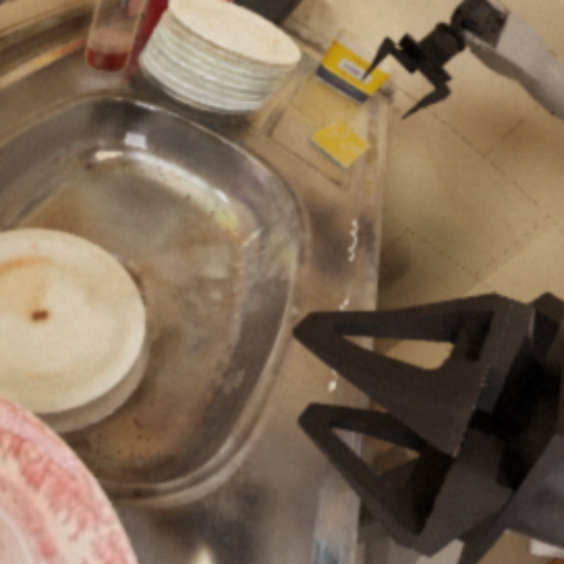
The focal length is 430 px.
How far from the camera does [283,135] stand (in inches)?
24.23

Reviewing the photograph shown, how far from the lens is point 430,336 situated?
15.4 centimetres

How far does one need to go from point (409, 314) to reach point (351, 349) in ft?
0.09

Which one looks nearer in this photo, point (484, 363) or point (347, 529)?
point (484, 363)

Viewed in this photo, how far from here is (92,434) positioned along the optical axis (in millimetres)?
344

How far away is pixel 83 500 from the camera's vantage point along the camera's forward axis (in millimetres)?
180

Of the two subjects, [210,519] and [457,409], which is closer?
[457,409]

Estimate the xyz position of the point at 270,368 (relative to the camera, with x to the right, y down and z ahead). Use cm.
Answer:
(-1.1, 7.5, 37.0)

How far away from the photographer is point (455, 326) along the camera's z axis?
0.488 feet

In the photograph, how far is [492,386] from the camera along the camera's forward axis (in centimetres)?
11.6

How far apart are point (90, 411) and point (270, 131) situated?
18.15 inches

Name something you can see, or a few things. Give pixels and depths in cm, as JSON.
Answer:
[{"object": "white plate", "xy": [25, 312], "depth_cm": 32.8}]

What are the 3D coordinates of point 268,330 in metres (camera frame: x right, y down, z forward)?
(-0.014, 0.049, 0.430)

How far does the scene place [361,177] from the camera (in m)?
0.66

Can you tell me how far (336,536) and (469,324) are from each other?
23.4 centimetres

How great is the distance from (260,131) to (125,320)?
0.35 m

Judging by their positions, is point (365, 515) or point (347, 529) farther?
point (365, 515)

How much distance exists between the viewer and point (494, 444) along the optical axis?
121 millimetres
